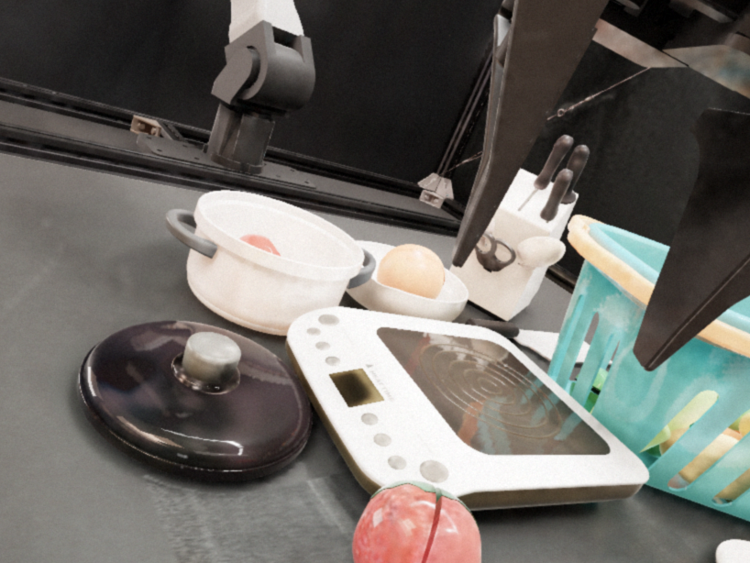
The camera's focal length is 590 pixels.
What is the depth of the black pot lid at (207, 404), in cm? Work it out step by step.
True size ≈ 10.9 cm
Edges: (79, 368), (309, 433)
Size in the image = sqrt((309 - 79)^2 + (433 - 368)^2) = 239 px
Depth = focal length * true size / size in the image = 590 * 10.9 / 239 = 26.9 cm
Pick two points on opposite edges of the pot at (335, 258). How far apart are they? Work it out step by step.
True size ≈ 11.8 cm
Edges: (165, 225), (342, 295)
Size in the image = sqrt((342 - 165)^2 + (295 - 225)^2) = 190 px
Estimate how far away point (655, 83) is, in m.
0.736
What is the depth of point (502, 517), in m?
0.300
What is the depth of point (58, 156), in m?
0.525
